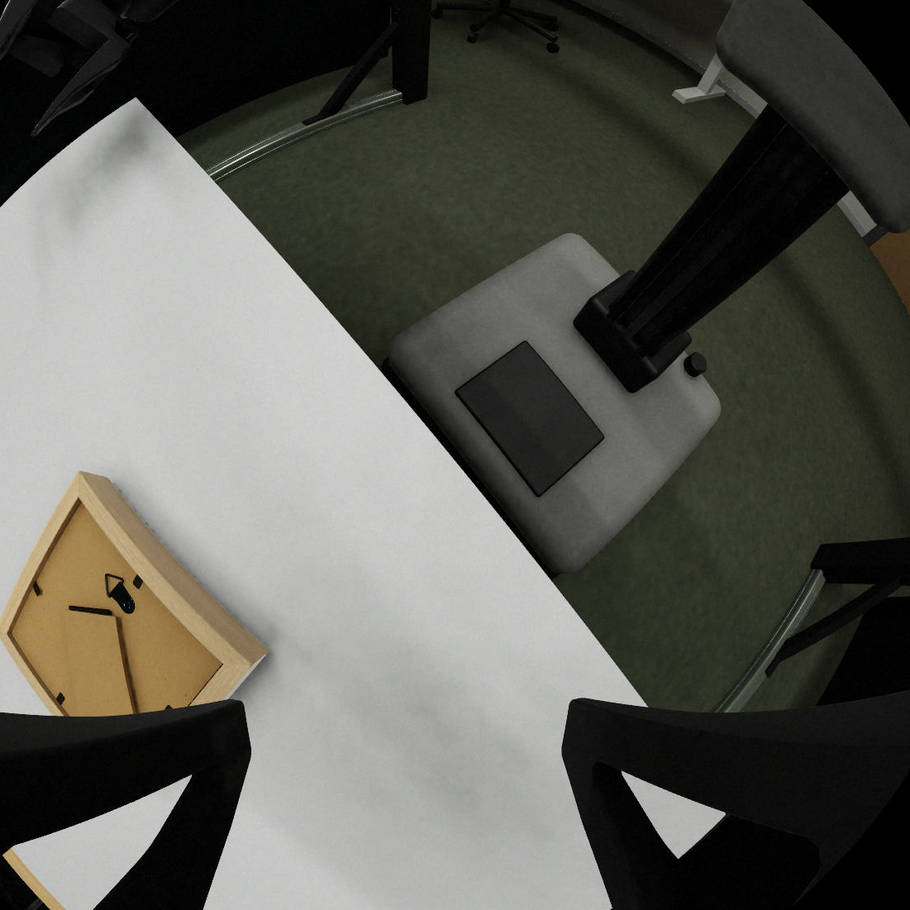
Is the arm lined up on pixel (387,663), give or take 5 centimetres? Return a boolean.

True

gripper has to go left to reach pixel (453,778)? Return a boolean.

False

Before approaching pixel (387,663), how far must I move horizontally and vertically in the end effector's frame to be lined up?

Left by 0.7 centimetres / down by 3.2 centimetres

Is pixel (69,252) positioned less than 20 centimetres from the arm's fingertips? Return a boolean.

False

